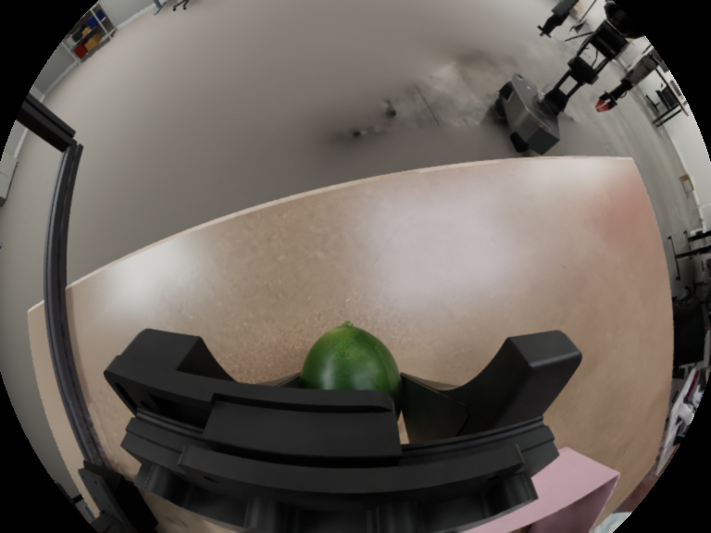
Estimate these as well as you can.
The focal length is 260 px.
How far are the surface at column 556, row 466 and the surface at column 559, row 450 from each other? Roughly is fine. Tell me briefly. About 0.05 m, straight-line.
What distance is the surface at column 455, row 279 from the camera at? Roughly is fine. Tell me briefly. Looks like 0.26 m.
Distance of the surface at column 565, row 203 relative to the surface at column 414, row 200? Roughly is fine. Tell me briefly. 0.25 m or so.
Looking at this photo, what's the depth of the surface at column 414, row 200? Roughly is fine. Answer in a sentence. I'd estimate 0.27 m.
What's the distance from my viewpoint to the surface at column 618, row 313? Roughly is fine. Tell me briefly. 0.26 m.
